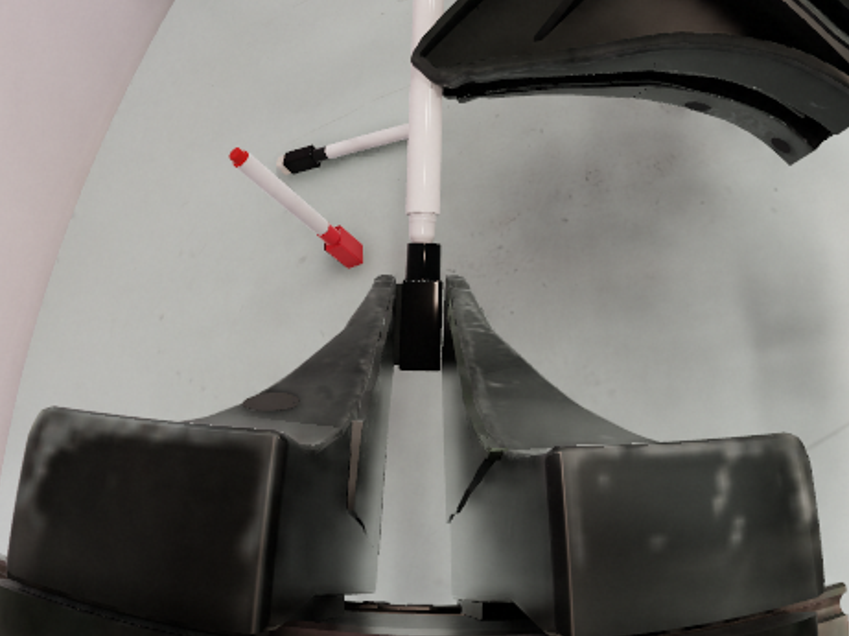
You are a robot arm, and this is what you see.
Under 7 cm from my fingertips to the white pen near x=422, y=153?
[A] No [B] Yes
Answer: [B] Yes
